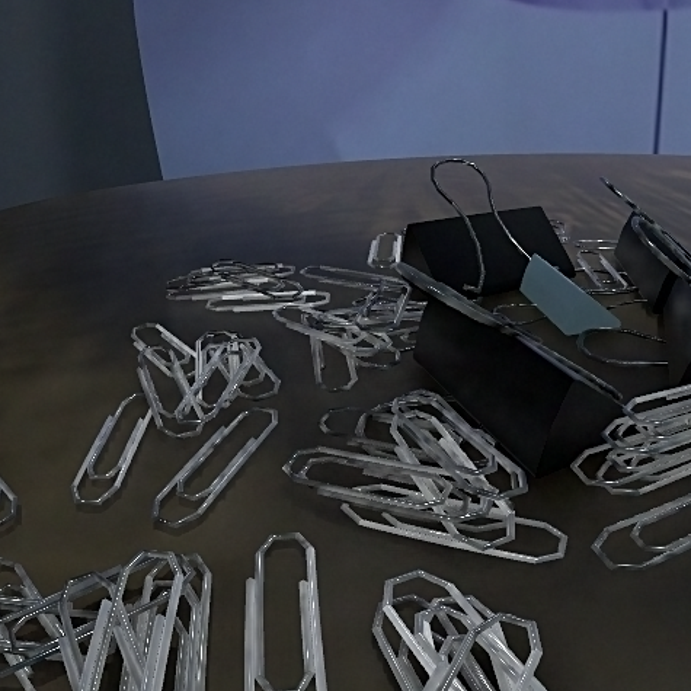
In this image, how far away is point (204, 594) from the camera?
0.053 m

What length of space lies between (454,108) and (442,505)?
686 mm

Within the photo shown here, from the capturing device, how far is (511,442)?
0.231ft

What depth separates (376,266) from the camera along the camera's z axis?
128 mm

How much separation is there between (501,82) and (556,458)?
0.667m

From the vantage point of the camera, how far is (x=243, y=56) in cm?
68.3

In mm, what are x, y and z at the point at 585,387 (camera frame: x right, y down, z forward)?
(26, 5, 63)

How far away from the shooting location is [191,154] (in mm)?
744

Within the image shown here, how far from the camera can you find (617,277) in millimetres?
117

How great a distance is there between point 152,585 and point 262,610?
0.012m

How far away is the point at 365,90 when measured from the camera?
2.258 ft

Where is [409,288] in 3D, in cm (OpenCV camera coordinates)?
(1.1, -1.0, 10.5)

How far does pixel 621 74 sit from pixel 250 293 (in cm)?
62.9

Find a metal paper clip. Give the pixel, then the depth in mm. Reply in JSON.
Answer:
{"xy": [255, 591], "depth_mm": 55}

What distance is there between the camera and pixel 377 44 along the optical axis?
0.661 meters
